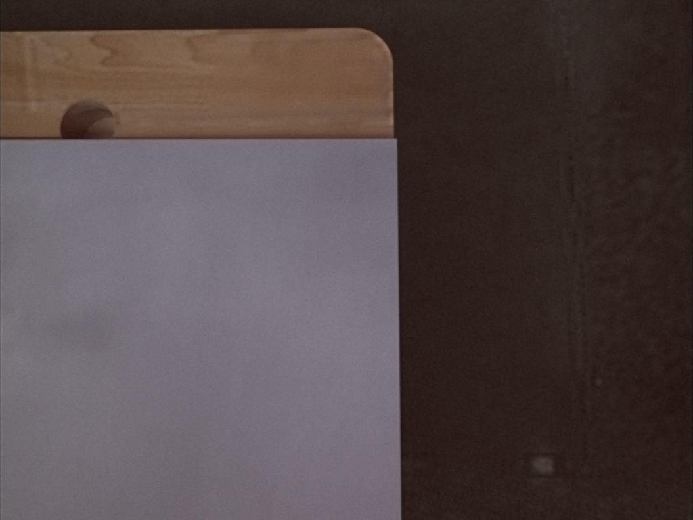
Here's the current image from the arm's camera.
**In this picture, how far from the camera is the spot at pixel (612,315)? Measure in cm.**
95.4

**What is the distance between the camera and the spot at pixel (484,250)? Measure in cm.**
97.1

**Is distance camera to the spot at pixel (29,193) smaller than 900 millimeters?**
yes

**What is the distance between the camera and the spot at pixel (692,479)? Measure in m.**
0.919

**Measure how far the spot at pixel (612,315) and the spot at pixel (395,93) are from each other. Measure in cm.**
56.9

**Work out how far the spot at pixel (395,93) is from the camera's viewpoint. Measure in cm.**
100.8

